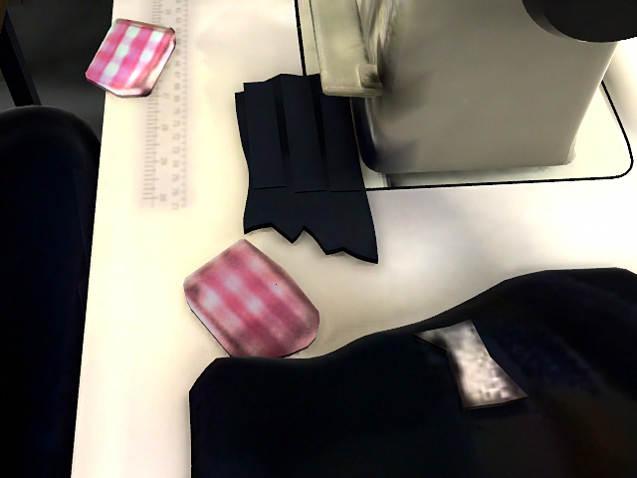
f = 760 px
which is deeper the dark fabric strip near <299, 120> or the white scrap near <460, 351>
The dark fabric strip.
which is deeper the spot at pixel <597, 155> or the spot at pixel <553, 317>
The spot at pixel <597, 155>.
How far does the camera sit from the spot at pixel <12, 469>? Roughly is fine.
Approx. 37 cm.
